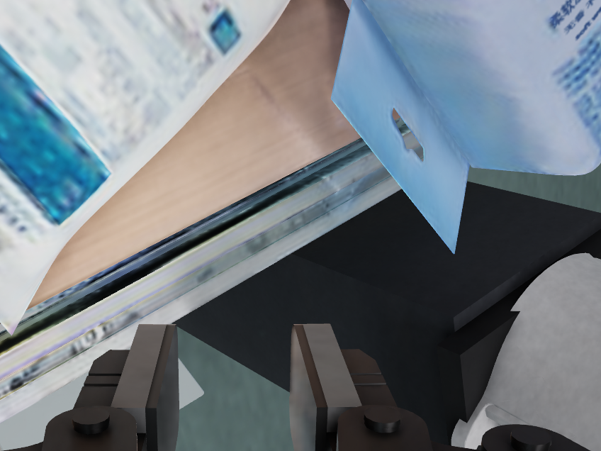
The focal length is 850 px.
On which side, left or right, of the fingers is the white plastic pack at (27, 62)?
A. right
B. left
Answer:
B.
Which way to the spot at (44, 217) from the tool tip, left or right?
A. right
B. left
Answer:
B.
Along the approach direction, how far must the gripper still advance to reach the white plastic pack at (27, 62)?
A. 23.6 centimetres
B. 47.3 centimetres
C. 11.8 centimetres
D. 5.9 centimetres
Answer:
C.
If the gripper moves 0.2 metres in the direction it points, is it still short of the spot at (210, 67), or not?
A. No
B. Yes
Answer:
A.
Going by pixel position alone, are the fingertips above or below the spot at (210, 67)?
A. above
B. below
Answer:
B.
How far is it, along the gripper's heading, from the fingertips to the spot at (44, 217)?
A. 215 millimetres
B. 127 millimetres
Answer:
B.
